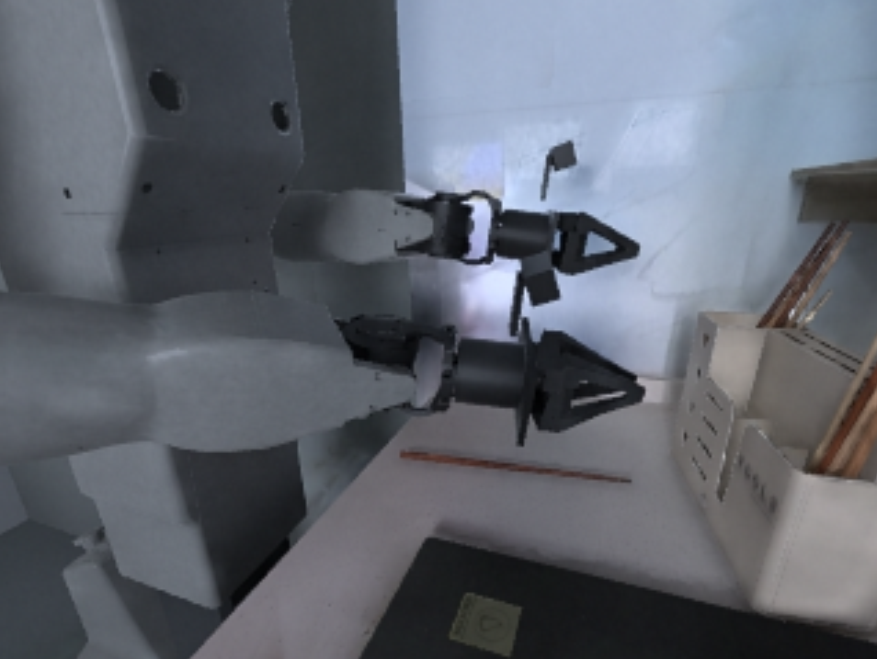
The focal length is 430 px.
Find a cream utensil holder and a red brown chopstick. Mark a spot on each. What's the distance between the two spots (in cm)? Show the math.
Cream utensil holder: at (732, 420), depth ≈ 37.3 cm
Red brown chopstick: at (861, 401), depth ≈ 27.8 cm
Gap in the image plane ≈ 3.5 cm
Depth gap = 37.3 − 27.8 = 9.5 cm
Distance = √(gap in the image plane² + depth gap²) = √(3.5² + 9.5²) = 10.1 cm
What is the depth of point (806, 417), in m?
0.340
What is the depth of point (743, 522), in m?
0.343
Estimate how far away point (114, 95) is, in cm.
28.7
